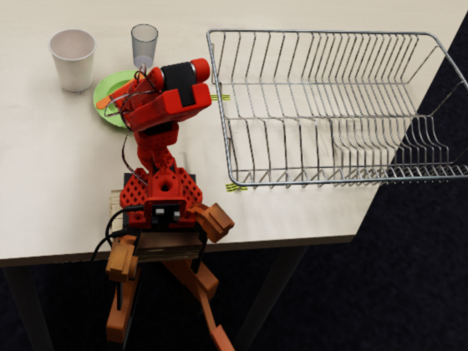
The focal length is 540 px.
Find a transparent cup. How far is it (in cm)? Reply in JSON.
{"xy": [150, 35], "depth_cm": 94.1}
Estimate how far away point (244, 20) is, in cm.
107.4
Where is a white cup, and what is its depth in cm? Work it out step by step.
Pixel: (69, 44)
Opposite edges: (67, 29), (86, 88)
Span in the image = √((86 − 67)² + (88 − 29)²) = 62 px
Real span ≈ 10.0 cm
Depth = focal length × real span / span in the image = 540 × 10.0 / 62 = 87.1 cm
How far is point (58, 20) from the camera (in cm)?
100.5
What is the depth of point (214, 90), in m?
0.95
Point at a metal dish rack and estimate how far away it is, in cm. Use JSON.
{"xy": [255, 185], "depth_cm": 72.5}
